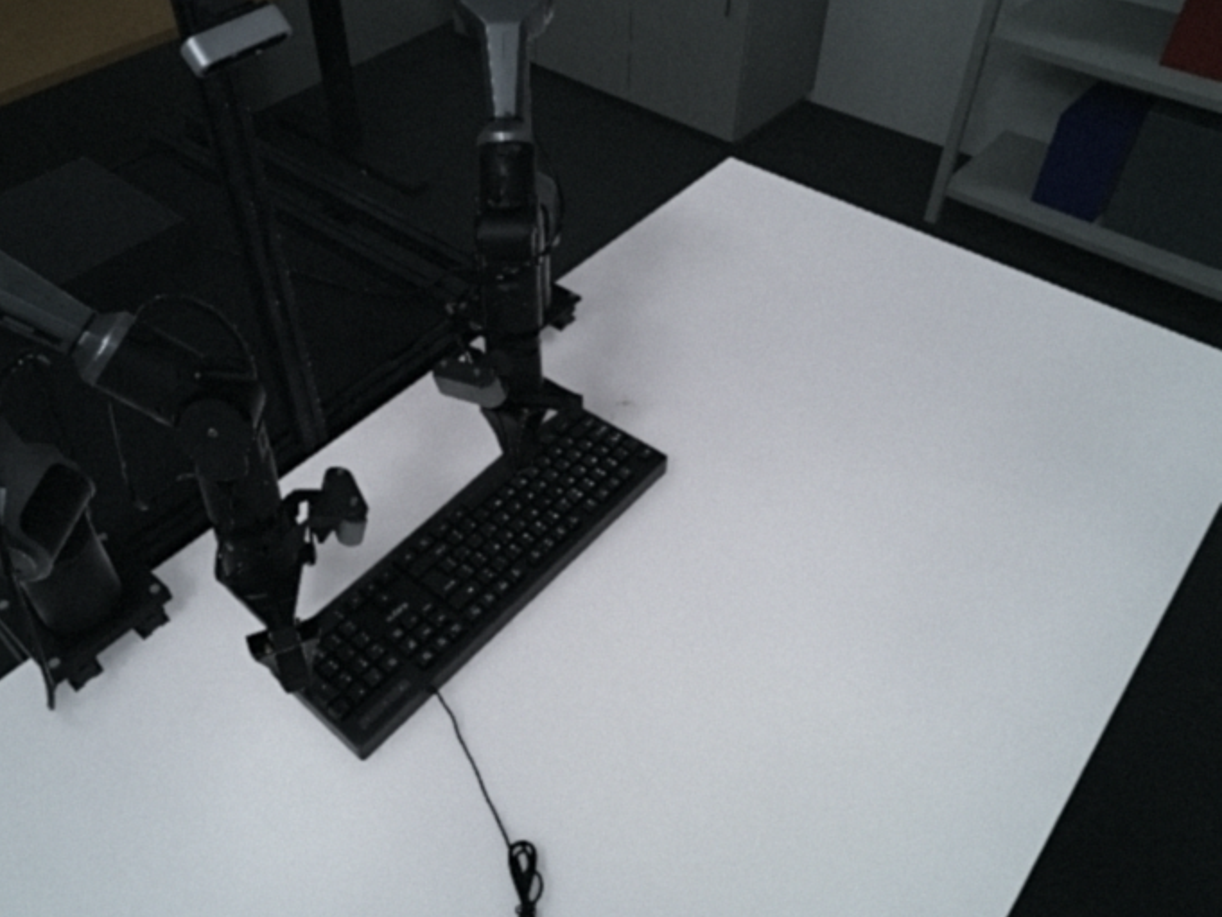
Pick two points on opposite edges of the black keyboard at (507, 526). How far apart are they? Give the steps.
Real span ~ 43.5 cm
Edges: (312, 714), (613, 425)
Apparent span = sqrt((613 - 312)**2 + (714 - 425)**2) = 417 px
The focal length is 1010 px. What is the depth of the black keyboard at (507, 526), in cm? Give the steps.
Depth = focal length * real span / apparent span = 1010 * 43.5 / 417 = 105.4 cm
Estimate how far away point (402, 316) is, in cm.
131.6
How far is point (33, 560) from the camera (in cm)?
82.9
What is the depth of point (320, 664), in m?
0.918
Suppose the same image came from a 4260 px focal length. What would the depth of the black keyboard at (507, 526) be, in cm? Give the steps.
Depth = focal length * real span / apparent span = 4260 * 43.5 / 417 = 444.4 cm
